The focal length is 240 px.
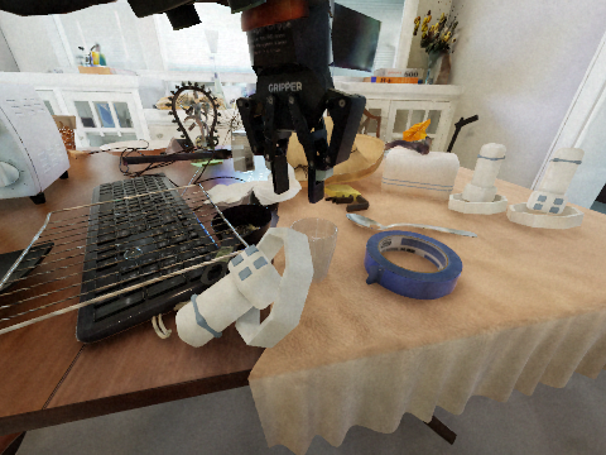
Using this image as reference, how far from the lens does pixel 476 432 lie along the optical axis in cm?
78.6

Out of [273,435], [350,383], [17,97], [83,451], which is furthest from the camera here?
[83,451]

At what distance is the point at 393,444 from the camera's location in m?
0.758

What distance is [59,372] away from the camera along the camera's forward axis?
18.6cm

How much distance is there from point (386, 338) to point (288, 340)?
8.7 centimetres

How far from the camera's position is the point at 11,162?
1.344 feet

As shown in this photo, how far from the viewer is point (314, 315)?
233mm

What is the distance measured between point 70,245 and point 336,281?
367 mm

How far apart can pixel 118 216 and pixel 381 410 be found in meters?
0.437

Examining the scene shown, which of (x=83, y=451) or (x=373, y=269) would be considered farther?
(x=83, y=451)

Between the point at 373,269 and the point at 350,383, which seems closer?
the point at 350,383

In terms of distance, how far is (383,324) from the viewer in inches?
8.81

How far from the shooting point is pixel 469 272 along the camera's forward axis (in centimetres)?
29.5

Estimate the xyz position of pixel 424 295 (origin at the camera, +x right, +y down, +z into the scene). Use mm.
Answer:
(128, 70, 251)

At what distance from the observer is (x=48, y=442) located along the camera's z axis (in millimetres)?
757

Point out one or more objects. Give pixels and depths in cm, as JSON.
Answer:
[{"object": "white rounded box", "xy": [421, 166], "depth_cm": 48.1}, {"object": "blue masking tape", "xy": [451, 274], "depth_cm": 25.2}, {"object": "white vr controller", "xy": [239, 302], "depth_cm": 19.1}]

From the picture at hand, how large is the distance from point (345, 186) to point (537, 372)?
0.405 m

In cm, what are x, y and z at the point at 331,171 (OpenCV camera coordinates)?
(2.9, -5.6, 24.0)
